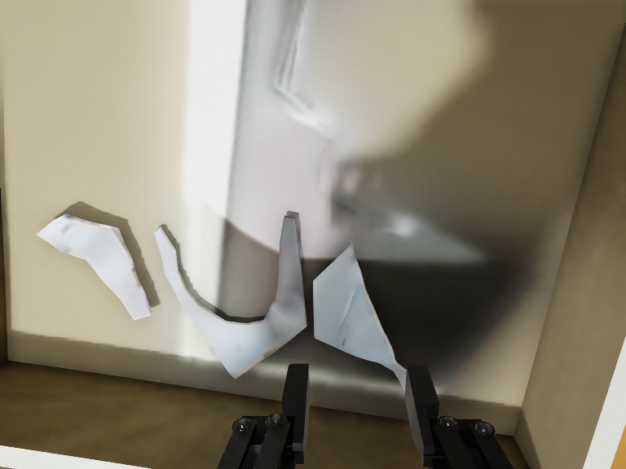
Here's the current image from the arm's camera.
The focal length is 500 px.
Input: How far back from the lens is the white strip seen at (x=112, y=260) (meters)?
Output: 0.27m.
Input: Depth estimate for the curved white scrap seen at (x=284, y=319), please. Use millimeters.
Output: 285mm.
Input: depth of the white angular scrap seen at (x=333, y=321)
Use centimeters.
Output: 28cm.
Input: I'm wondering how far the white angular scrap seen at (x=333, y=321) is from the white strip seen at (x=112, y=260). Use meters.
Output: 0.13m.
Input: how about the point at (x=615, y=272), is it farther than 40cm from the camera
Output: Nope.
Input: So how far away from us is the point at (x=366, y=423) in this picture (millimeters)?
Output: 295mm.
